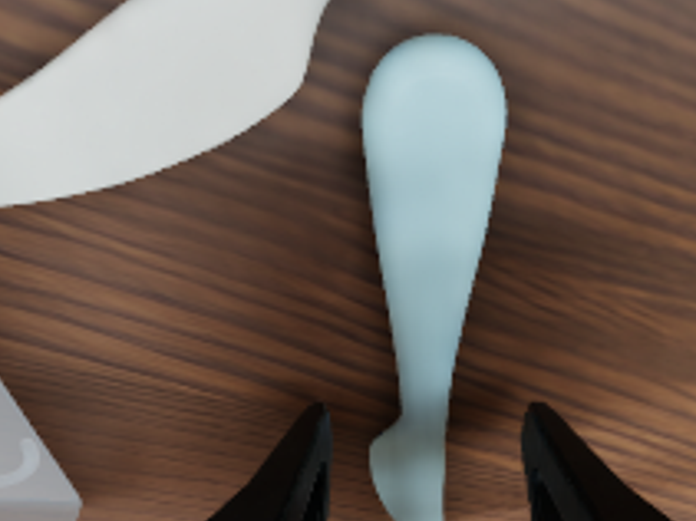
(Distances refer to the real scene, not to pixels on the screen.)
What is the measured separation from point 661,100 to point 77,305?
12.2cm

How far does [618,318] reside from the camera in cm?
12.1

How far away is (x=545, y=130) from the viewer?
0.315 ft

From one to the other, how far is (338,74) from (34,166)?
0.053m

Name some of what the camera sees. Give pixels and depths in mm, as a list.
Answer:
- pale blue knife (450, 113): 86 mm

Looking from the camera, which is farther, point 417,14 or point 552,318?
point 552,318

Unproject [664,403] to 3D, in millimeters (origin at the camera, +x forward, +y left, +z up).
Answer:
(139, -84, -38)

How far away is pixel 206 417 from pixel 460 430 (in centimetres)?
7.0

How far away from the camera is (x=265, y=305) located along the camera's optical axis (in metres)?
0.127

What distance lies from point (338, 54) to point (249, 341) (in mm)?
70

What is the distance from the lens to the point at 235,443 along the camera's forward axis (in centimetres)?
16.4

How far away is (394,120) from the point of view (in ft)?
0.288

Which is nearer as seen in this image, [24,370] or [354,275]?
[354,275]

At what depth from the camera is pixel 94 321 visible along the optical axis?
13.5 cm

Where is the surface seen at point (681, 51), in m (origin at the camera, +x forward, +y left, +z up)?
(0.086, -0.051, 0.031)

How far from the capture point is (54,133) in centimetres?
9.9

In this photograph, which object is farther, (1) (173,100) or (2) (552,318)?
(2) (552,318)

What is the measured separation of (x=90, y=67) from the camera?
0.299 feet
